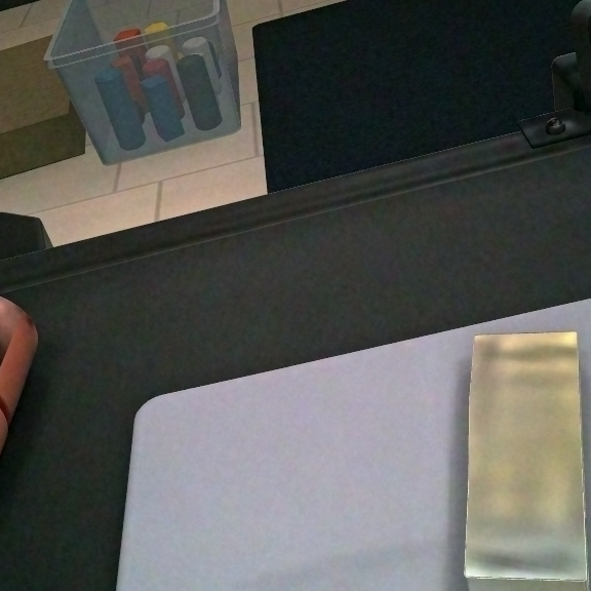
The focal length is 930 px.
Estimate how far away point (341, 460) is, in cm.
24.4
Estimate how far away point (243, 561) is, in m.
0.23
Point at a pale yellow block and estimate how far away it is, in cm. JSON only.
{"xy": [525, 421], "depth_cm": 22.4}
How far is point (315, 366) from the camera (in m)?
0.28
